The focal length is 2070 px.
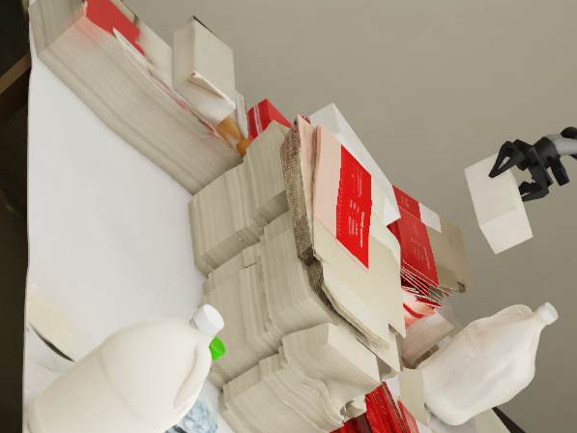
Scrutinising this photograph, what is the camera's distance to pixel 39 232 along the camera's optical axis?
3.310m

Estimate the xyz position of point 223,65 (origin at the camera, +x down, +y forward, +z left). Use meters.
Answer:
(-0.287, 3.924, 0.123)

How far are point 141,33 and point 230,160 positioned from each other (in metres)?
0.290

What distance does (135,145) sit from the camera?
3.811 metres

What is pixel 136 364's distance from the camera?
9.263 ft

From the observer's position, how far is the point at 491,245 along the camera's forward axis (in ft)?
13.401

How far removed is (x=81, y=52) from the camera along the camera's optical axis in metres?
3.726

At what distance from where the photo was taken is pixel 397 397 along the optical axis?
156.04 inches

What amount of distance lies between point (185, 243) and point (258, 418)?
1.527 ft

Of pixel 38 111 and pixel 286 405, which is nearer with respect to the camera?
pixel 286 405

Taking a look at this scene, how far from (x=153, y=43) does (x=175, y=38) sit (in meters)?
0.099

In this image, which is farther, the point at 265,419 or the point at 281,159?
the point at 281,159

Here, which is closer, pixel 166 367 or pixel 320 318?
pixel 166 367

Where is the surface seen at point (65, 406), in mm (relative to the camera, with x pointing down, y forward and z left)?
(263, 2868, 309)

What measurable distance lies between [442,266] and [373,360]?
0.793m

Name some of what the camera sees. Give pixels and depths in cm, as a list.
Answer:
- flattened carton (344, 206): 351.8 cm
- white plastic jug (491, 380): 407.1 cm
- white block (492, 216): 406.4 cm
- flat carton (437, 259): 414.7 cm

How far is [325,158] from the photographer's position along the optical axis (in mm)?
3525

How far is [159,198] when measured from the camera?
12.343 feet
